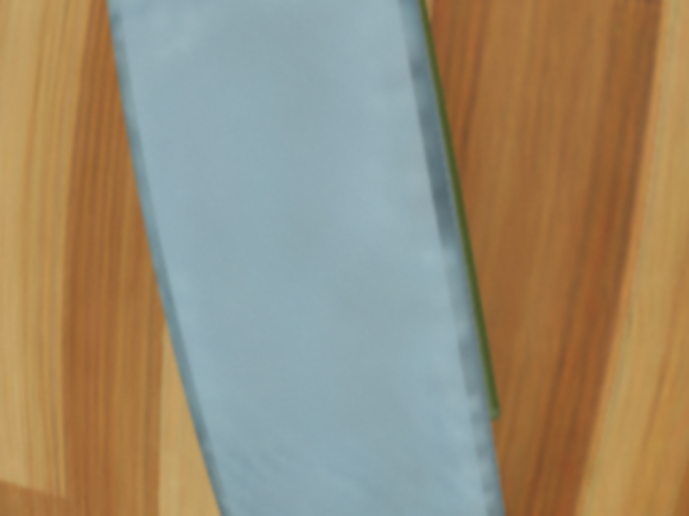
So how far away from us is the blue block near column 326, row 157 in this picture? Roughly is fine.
Somewhere near 6 cm.
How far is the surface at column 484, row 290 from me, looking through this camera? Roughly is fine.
Close to 18 cm.
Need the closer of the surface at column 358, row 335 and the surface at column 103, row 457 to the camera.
The surface at column 358, row 335.
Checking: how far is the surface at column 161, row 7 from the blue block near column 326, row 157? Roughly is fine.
Just about 2 cm.
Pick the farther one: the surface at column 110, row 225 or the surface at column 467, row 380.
That's the surface at column 110, row 225.
